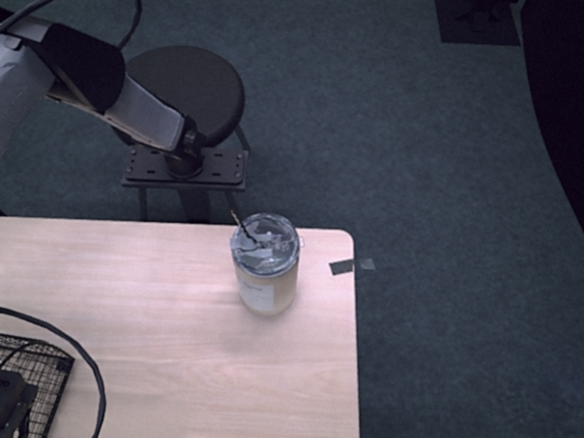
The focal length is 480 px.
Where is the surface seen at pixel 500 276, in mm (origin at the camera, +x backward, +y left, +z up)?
(-1426, -623, -173)

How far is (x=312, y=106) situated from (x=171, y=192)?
59.4cm

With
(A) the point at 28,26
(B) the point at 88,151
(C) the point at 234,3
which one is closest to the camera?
(A) the point at 28,26

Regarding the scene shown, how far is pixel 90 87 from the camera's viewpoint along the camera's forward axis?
0.433 meters

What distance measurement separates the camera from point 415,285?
1.405m

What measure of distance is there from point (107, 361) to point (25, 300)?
16.6 centimetres

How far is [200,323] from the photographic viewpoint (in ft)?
2.342

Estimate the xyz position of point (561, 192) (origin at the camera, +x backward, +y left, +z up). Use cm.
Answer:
(-157.7, -89.1, 8.9)

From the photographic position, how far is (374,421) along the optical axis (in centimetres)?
122.5

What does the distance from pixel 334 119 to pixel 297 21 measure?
0.523 meters

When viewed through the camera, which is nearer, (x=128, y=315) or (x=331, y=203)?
(x=128, y=315)

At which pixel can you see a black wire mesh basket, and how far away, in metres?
[67, 367], 0.672 metres

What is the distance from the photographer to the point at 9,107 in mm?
377

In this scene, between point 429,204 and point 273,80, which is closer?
point 429,204

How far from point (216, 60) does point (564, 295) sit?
46.91 inches

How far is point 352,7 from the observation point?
1.979 meters

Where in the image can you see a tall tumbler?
[260,296]

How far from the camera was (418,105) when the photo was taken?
173.7 centimetres

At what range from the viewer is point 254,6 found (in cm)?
196.2
